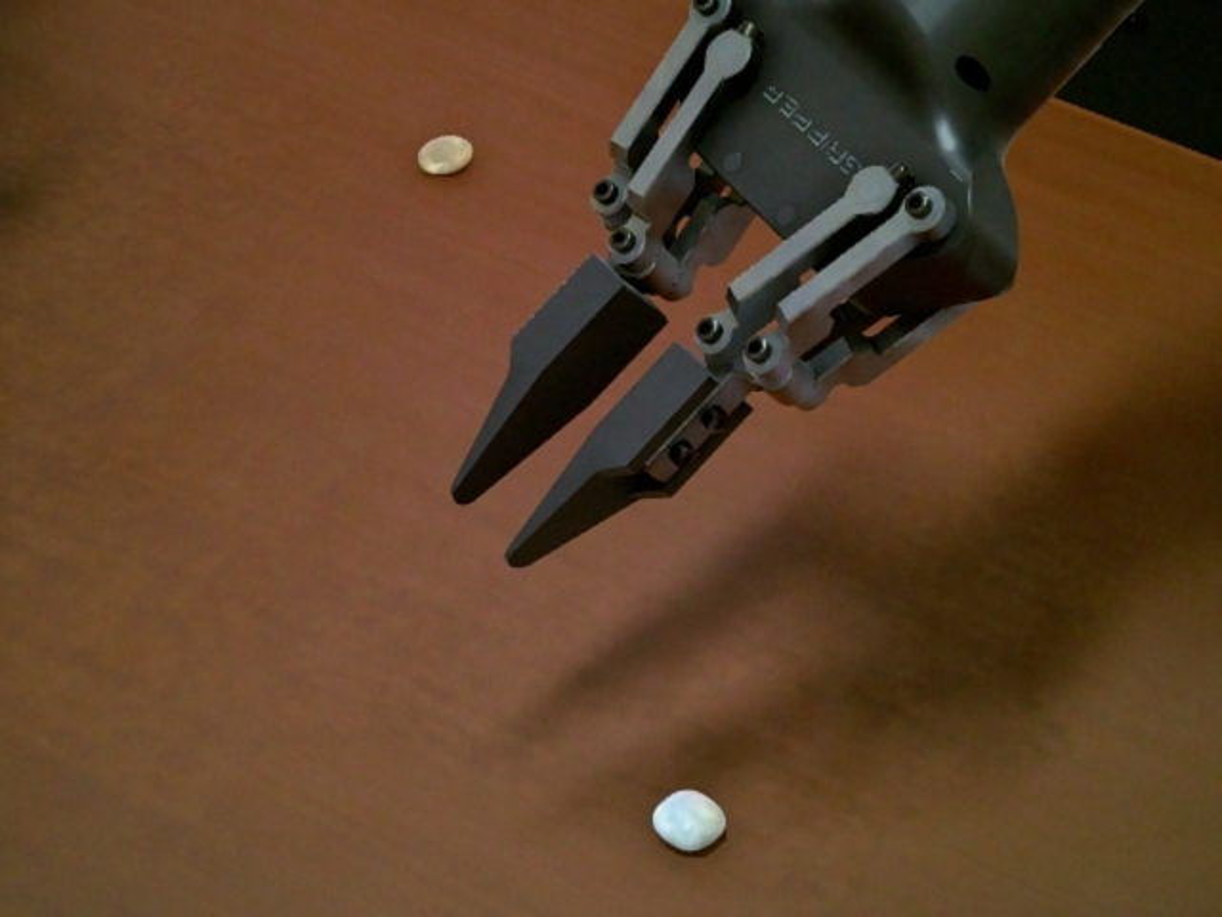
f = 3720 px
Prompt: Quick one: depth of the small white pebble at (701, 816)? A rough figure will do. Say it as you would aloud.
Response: Eighty-three centimetres.

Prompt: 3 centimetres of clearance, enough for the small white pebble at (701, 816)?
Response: Yes.

